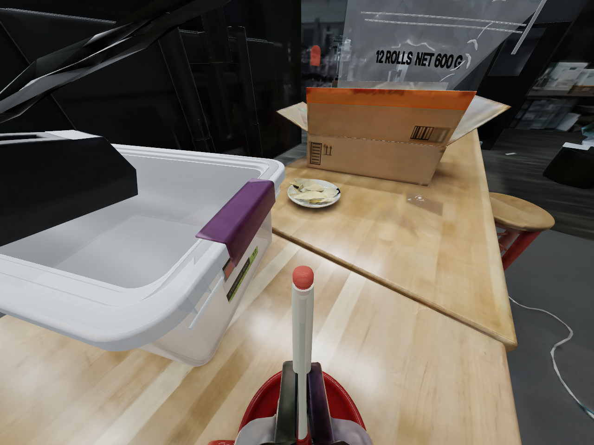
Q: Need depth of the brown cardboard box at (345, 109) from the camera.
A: 50.5 centimetres
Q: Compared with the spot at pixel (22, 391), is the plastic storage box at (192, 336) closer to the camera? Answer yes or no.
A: yes
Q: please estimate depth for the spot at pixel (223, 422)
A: 18.8 centimetres
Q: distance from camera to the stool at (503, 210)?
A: 98.6 centimetres
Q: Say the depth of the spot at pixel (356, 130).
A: 53.7 centimetres
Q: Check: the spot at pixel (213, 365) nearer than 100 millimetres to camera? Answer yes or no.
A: no
